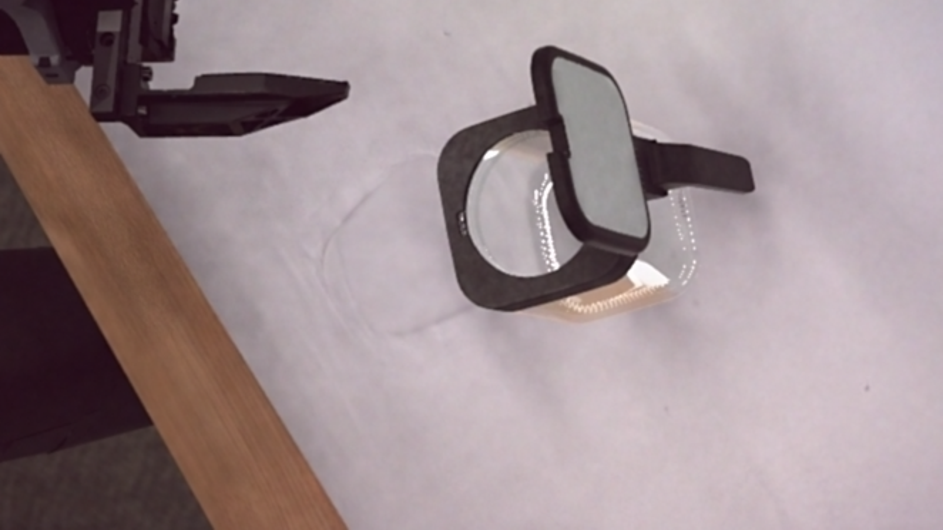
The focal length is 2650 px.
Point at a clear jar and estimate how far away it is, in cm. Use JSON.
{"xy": [610, 184], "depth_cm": 96.3}
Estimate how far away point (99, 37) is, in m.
0.942
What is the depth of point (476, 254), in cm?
103.3
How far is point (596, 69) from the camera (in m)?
0.982
